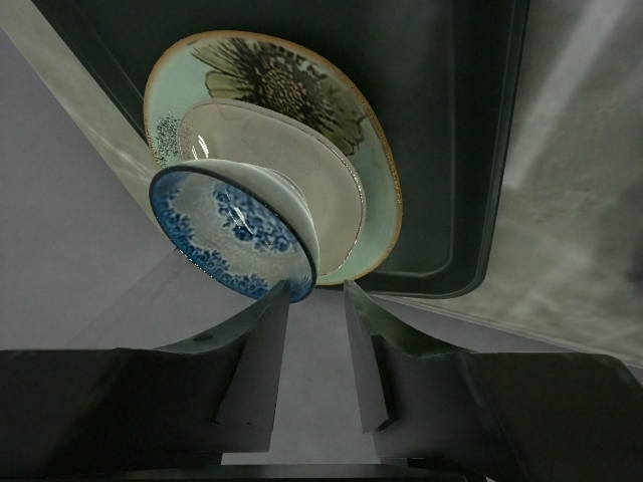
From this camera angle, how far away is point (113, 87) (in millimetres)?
172

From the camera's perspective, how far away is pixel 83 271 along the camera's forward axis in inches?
11.05

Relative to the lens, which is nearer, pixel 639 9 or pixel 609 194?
pixel 639 9

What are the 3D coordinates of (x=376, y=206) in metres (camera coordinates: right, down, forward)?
(0.037, -0.024, 0.155)

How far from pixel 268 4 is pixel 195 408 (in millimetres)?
169

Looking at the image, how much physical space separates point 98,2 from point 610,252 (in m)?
0.361

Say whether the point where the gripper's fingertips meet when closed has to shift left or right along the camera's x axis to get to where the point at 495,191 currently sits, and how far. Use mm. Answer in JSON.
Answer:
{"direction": "right", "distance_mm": 100}

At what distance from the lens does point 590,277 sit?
162 millimetres

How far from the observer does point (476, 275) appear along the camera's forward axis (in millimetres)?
174

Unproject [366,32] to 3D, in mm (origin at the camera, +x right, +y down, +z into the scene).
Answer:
(22, -101, 111)

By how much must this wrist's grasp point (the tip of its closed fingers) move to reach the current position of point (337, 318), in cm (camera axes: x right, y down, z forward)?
(2.2, 7.6, 14.2)

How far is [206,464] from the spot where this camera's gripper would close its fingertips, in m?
0.094

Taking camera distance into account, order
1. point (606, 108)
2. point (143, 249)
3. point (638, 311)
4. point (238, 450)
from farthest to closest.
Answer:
point (143, 249)
point (638, 311)
point (606, 108)
point (238, 450)

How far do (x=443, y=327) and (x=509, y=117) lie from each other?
0.233 metres

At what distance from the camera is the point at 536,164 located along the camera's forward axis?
0.127 metres

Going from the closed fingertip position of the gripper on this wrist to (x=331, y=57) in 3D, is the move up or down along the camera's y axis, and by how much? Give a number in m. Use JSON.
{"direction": "up", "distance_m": 0.118}

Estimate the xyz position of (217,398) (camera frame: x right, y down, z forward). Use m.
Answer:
(-0.025, 0.038, 0.055)

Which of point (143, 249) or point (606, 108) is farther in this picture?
point (143, 249)

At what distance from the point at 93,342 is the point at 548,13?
46.3 cm

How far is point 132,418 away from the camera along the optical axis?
1.27 inches

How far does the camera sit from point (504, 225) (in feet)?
0.515

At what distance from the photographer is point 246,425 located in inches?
2.87

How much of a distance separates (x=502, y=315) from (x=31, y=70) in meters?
0.509

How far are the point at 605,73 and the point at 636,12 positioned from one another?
19mm

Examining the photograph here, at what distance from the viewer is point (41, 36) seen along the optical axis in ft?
0.589

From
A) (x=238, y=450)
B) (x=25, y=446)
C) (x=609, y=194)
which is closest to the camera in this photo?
(x=25, y=446)
